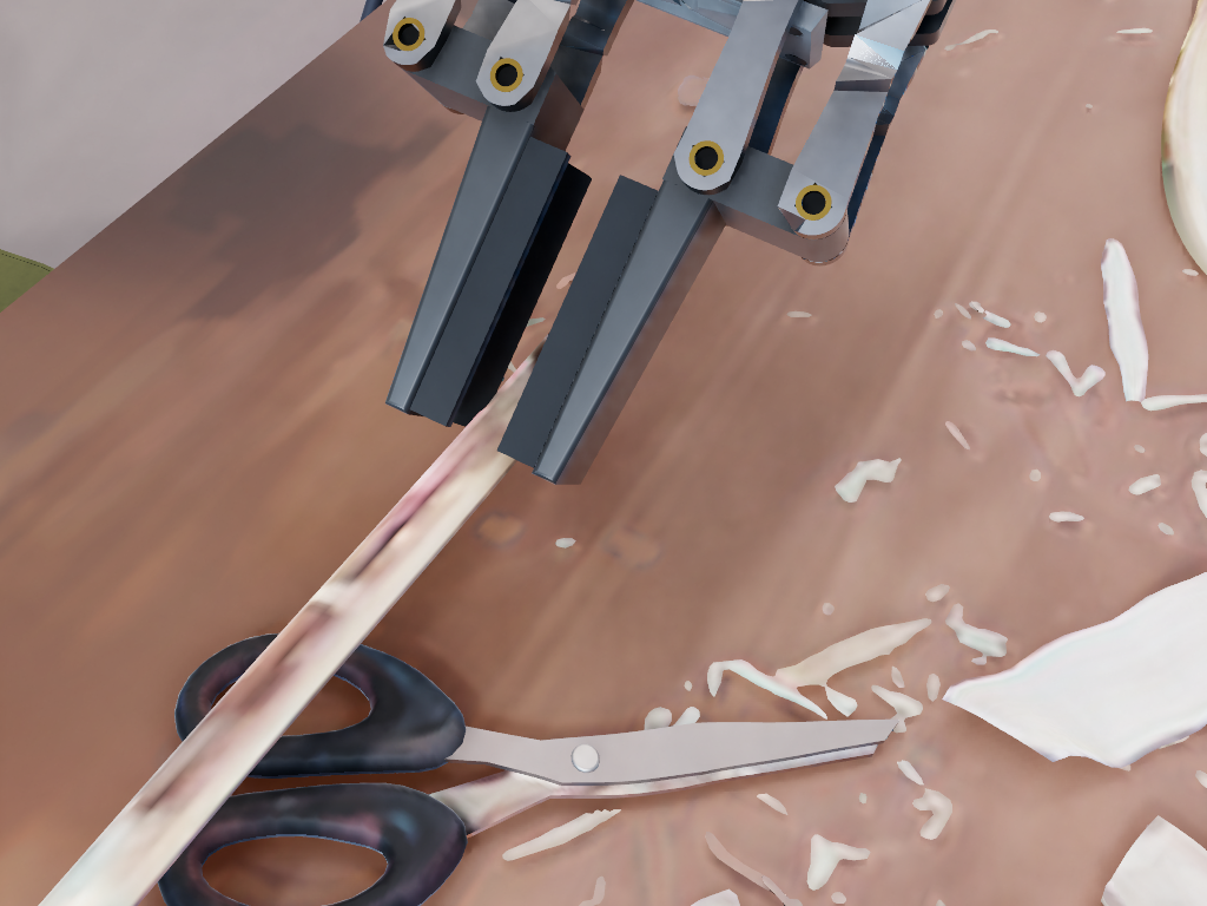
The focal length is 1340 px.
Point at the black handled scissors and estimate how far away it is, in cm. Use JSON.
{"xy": [660, 763], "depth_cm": 26.0}
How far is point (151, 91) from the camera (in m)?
1.546
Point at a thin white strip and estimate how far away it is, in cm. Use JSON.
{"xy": [1122, 286], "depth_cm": 35.8}
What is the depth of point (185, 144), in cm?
149.2
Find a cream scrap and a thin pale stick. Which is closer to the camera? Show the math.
Cream scrap: pixel (882, 635), depth ≈ 28.5 cm
Thin pale stick: pixel (336, 623), depth ≈ 22.5 cm
Depths: 22.5 < 28.5
Closer to the camera: thin pale stick
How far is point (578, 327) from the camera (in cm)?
23.7
